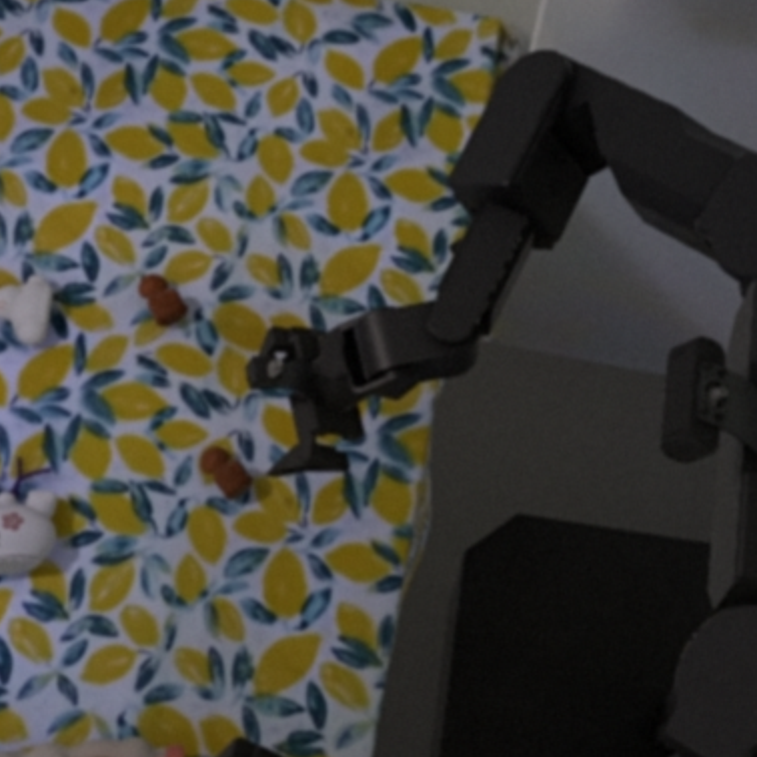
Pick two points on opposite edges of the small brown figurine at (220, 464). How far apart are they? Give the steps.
Actual span ≈ 6.2 cm
Edge pixels: (206, 448), (244, 493)
Span in the image = sqrt((244 - 206)^2 + (493 - 448)^2) = 59 px
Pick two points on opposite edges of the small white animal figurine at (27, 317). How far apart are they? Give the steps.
Actual span ≈ 6.8 cm
Edge pixels: (17, 286), (37, 344)
Span in the image = sqrt((37 - 17)^2 + (344 - 286)^2) = 61 px
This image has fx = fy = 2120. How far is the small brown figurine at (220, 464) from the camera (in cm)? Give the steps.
Depth = focal length * actual span / span in the image = 2120 * 6.2 / 59 = 222.8 cm
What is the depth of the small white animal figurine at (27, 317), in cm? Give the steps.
Depth = focal length * actual span / span in the image = 2120 * 6.8 / 61 = 236.3 cm
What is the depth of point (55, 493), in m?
2.199
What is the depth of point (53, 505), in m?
2.195
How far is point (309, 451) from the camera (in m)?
1.994
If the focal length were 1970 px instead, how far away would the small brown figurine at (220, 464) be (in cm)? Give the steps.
Depth = focal length * actual span / span in the image = 1970 * 6.2 / 59 = 207.0 cm
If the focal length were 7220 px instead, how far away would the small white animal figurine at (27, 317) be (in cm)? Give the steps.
Depth = focal length * actual span / span in the image = 7220 * 6.8 / 61 = 804.9 cm
